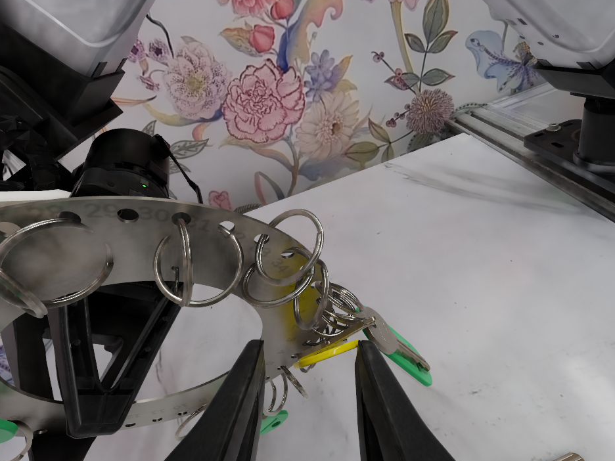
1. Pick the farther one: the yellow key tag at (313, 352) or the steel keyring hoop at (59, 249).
the yellow key tag
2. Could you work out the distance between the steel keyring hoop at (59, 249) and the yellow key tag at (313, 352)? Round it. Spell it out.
nine centimetres
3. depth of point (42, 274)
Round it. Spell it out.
seven centimetres
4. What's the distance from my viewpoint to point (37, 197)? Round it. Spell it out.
fifteen centimetres
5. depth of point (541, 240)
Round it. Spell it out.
thirty centimetres
